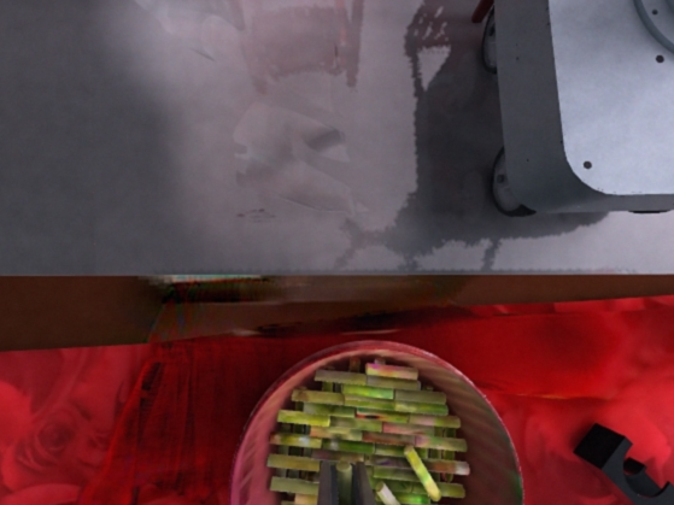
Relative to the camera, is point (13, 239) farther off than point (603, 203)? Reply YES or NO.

YES

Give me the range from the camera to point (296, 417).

approximately 21.7 cm

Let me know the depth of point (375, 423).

approximately 21.9 cm

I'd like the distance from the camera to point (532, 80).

approximately 50.6 cm

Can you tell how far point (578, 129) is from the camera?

approximately 45.2 cm

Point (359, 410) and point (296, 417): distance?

approximately 4.5 cm

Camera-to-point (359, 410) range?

approximately 21.9 cm

